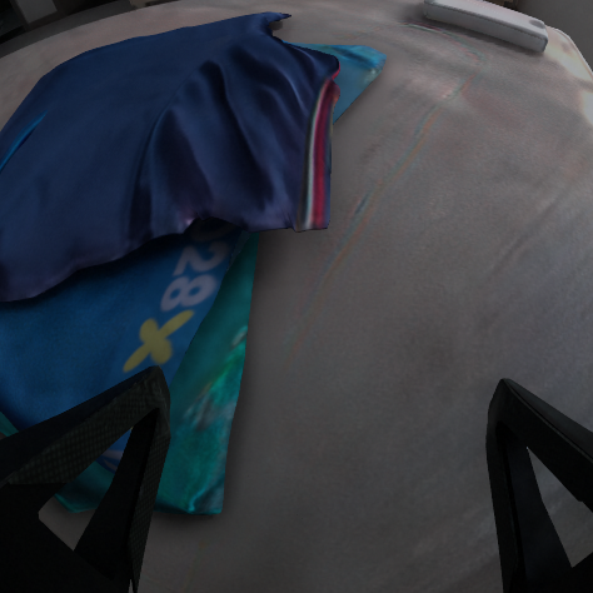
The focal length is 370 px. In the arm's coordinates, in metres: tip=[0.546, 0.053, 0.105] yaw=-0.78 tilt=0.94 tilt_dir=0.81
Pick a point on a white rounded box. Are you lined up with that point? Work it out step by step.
White rounded box: at (448, 3)
Where the gripper would land if lowered vertically: (331, 421)
Offset right in the picture ≈ 0.119 m
Offset up in the picture ≈ 0.424 m
Picture right, in the arm's axes = (cos(yaw), sin(yaw)) = (cos(-0.78), sin(-0.78)) = (0.711, -0.703)
Picture up, in the arm's axes = (-sin(yaw), cos(yaw)) = (0.703, 0.711)
Move = offset right × picture right + offset up × picture up = 0.119 × (0.711, -0.703) + 0.424 × (0.703, 0.711) = (0.383, 0.218) m
Target = tip + move = (0.546, 0.053) + (0.383, 0.218) = (0.929, 0.271) m
Length of the move = √(0.383² + 0.218²) = 0.441 m
Lined up (within 0.02 m)? 0.441 ≥ 0.02, so no
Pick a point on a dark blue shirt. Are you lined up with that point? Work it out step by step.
Dark blue shirt: at (68, 197)
Where the gripper would land if lowered vertically: (331, 421)
Offset right in the picture ≈ -0.165 m
Offset up in the picture ≈ 0.113 m
Picture right, in the arm's axes = (cos(yaw), sin(yaw)) = (cos(-0.78), sin(-0.78)) = (0.711, -0.703)
Picture up, in the arm's axes = (-sin(yaw), cos(yaw)) = (0.703, 0.711)
Move = offset right × picture right + offset up × picture up = -0.165 × (0.711, -0.703) + 0.113 × (0.703, 0.711) = (-0.038, 0.196) m
Target = tip + move = (0.546, 0.053) + (-0.038, 0.196) = (0.508, 0.249) m
Length of the move = √((-0.038)² + 0.196²) = 0.200 m
Lined up (within 0.02 m)? 0.200 ≥ 0.02, so no
